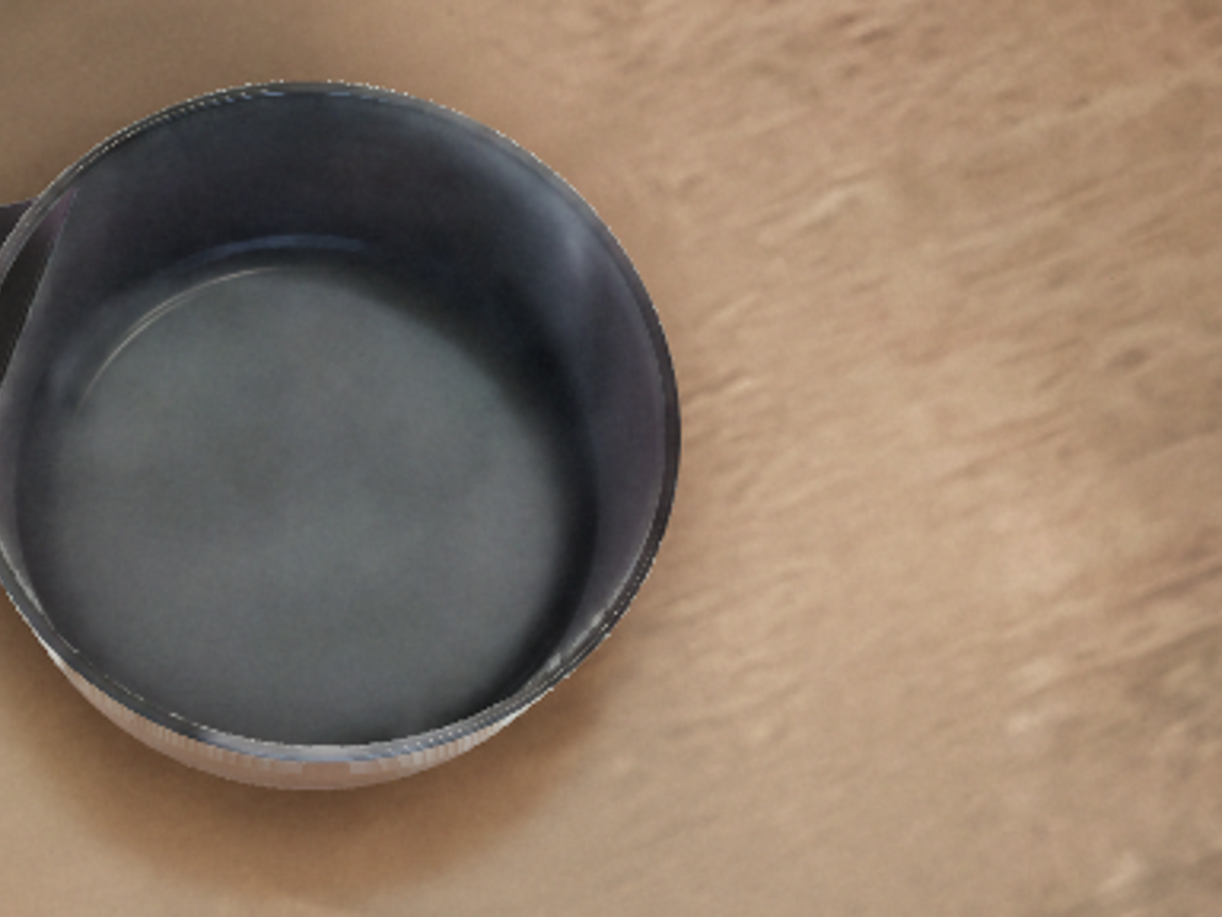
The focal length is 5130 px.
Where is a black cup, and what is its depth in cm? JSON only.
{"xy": [424, 517], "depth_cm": 62.8}
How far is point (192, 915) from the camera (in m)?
0.614
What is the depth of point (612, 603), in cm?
58.7
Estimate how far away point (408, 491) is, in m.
0.628
